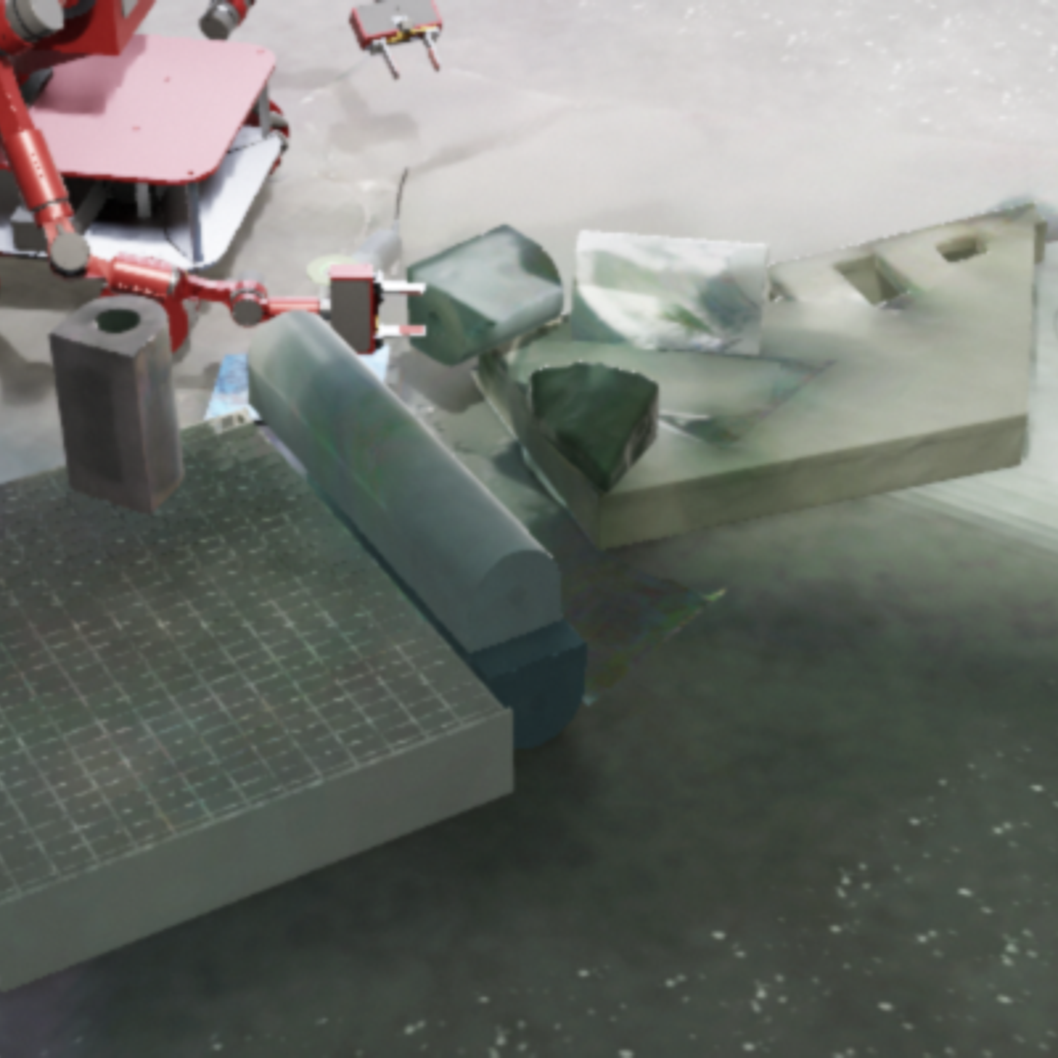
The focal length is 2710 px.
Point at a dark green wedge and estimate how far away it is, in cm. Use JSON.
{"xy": [599, 411], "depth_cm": 446.7}
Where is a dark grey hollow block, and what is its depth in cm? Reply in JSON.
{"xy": [107, 437], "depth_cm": 423.5}
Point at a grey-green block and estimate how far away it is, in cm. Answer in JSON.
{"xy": [522, 297], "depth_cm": 468.6}
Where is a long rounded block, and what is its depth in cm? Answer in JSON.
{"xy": [464, 551], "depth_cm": 397.4}
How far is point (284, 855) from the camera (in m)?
3.827
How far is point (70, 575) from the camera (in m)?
4.176
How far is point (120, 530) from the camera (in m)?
4.263
